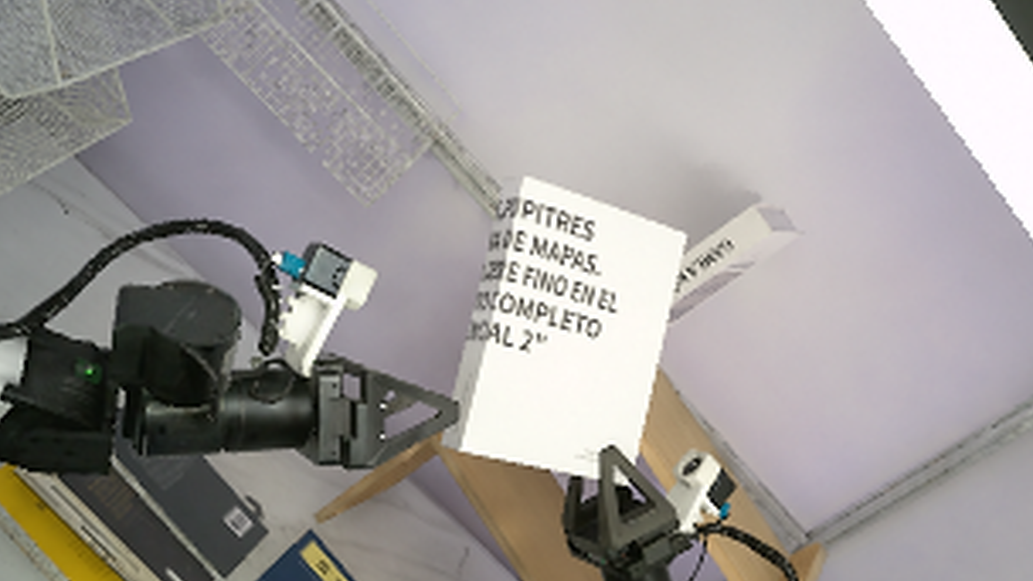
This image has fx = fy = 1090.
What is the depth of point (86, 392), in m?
0.68
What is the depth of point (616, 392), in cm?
88.9
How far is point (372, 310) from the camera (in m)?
1.51
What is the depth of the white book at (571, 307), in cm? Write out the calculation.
Actual size ≈ 21.5 cm
Endpoints: (535, 464), (596, 200)
Apparent size = √((596 - 535)² + (464 - 200)²) = 271 px
Depth = focal length · actual size / apparent size = 1090 · 21.5 / 271 = 86.5 cm
